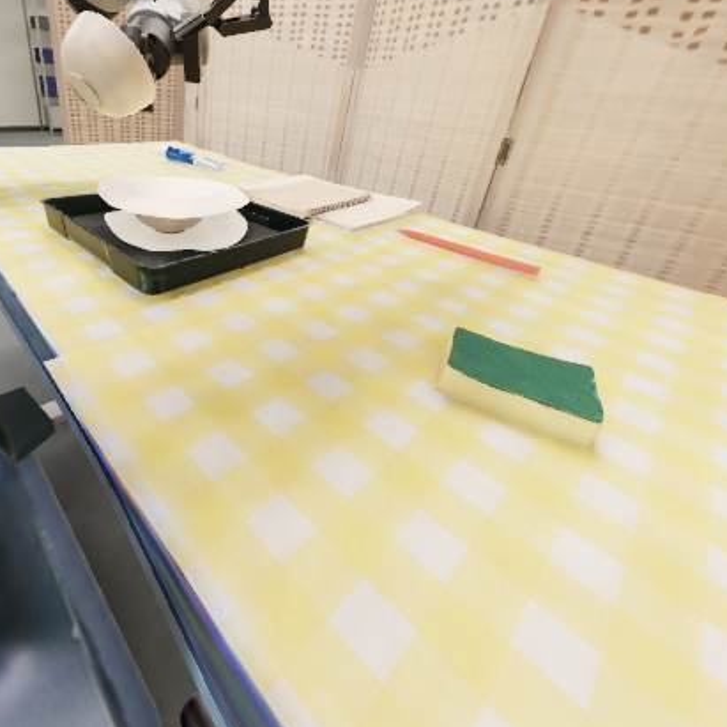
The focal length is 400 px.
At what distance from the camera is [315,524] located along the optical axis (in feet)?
0.76

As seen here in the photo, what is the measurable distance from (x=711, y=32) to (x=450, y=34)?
0.37 m

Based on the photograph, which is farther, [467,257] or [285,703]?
[467,257]

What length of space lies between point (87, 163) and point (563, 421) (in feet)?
3.21

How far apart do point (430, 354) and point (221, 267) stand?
0.769 feet

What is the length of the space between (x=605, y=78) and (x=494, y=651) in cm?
82.6

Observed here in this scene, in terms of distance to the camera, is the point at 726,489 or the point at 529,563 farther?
the point at 726,489

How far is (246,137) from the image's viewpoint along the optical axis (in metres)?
1.07

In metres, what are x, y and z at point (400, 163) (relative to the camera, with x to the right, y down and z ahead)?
(0.063, -0.502, 0.937)

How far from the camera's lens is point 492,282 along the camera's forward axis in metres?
0.57

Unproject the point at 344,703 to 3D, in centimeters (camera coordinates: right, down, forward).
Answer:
(-1.8, 11.9, 18.2)

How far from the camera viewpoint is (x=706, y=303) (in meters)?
0.64

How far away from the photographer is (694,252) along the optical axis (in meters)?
0.87

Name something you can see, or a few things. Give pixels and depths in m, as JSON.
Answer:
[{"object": "large cream notebook", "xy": [375, 214], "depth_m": 0.704}, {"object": "white plate", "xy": [195, 197], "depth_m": 0.425}]

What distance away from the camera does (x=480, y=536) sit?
0.26 metres

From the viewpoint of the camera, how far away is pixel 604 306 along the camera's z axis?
57.2cm

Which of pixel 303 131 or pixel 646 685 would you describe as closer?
pixel 646 685

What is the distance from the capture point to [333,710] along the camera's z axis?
0.18m
